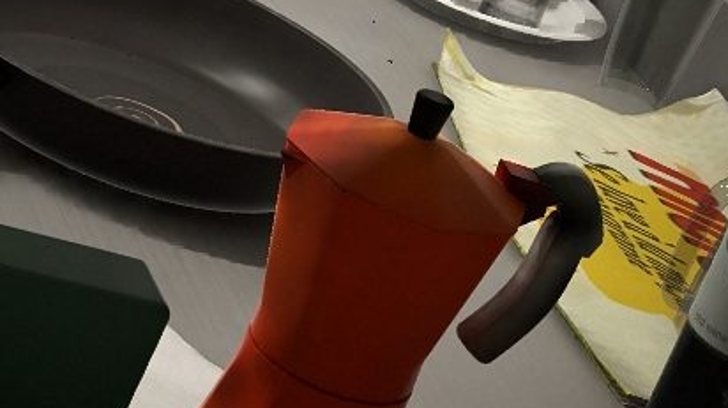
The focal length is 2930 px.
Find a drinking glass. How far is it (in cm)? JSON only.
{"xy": [638, 48], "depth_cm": 221.1}
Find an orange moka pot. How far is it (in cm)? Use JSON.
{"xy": [338, 340], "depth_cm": 125.1}
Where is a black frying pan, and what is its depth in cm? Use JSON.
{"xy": [41, 13], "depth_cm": 192.0}
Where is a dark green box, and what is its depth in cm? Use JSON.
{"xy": [69, 350], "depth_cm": 111.5}
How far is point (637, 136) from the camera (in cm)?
215.7
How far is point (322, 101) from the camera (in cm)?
190.3
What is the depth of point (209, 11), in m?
1.951
